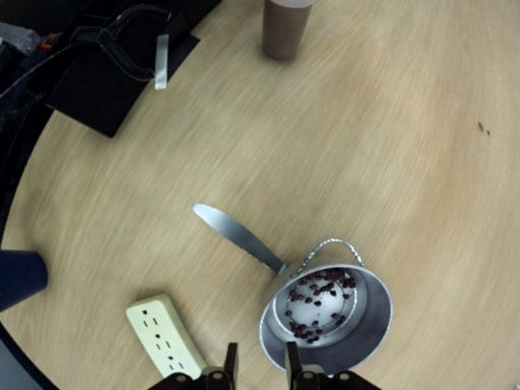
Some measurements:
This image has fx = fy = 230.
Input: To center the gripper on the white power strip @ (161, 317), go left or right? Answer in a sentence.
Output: It's left for the white power strip @ (161, 317).
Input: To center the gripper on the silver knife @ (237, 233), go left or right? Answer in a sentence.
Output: It's left for the silver knife @ (237, 233).
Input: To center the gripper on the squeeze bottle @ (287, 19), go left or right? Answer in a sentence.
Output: It's right for the squeeze bottle @ (287, 19).
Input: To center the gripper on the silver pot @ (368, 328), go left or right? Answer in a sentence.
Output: It's right for the silver pot @ (368, 328).
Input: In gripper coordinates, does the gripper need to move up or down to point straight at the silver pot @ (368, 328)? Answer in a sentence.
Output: It's down.
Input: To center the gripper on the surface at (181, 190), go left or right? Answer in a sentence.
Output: It's left for the surface at (181, 190).
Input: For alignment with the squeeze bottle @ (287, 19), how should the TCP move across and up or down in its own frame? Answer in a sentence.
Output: The gripper should go 2.5 cm to the right and 27.8 cm up.
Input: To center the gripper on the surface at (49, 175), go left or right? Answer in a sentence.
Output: It's left for the surface at (49, 175).
